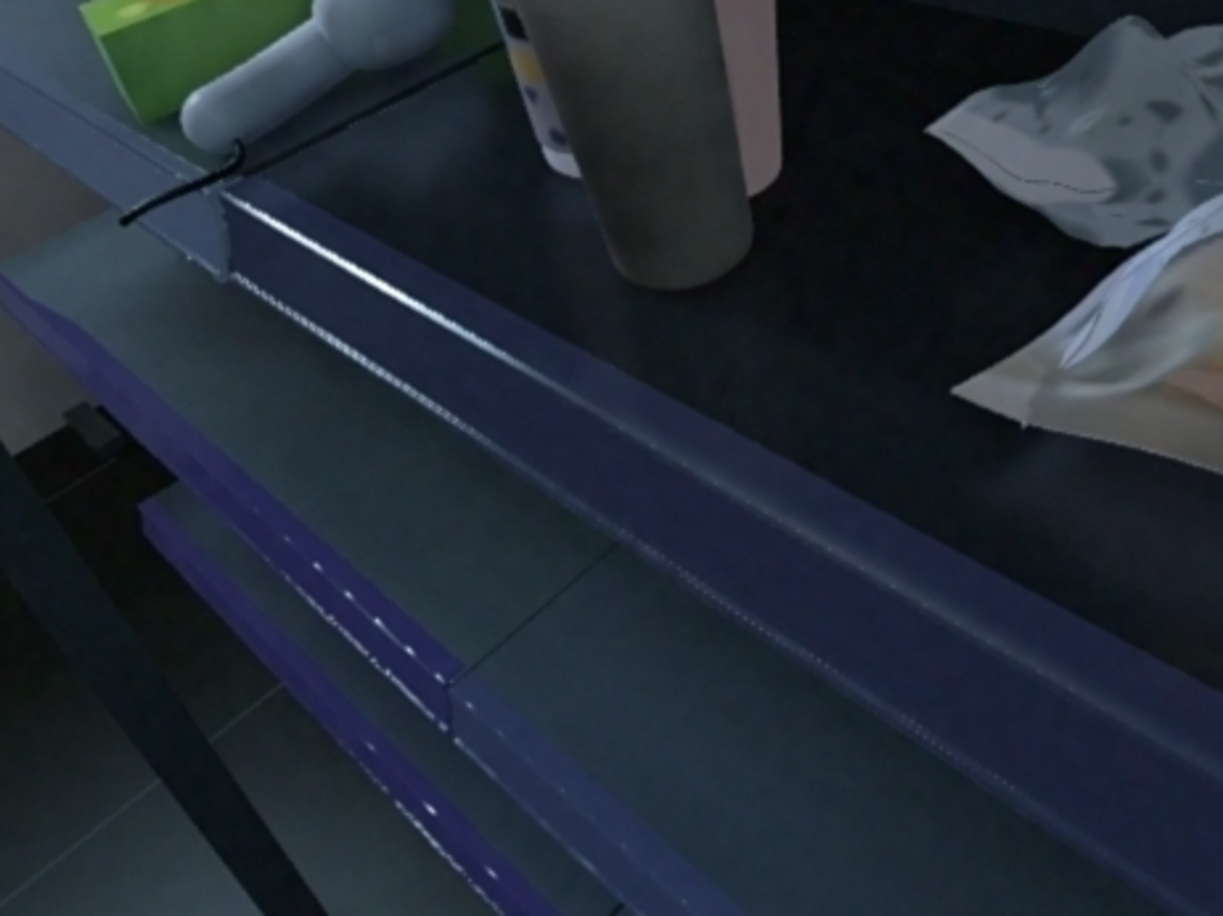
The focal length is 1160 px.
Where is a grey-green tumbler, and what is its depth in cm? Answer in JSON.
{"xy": [668, 101], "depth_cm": 36.5}
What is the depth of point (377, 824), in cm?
122.2
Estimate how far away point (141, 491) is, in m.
1.712
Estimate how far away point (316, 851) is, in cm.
120.8
